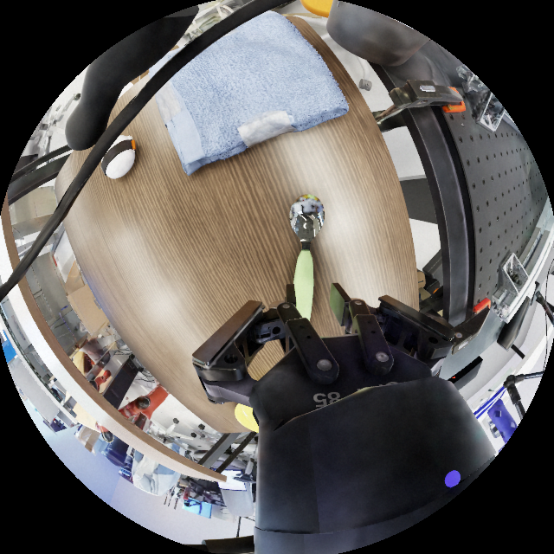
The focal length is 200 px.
The distance from the point at 267,68 to the green handled spoon at 311,206 is 138 millimeters.
In this image, the depth of the green handled spoon at 311,206 is roughly 168 millimeters.
The point at 451,290 appears at a camera distance of 170 millimeters.
As for the point at 164,149 and the point at 106,289, the farther away is the point at 106,289.
For the point at 113,295 versus the point at 267,68, the deeper object is the point at 113,295.
A straight line from the point at 113,295 to the point at 164,149 would be 212 millimeters long.
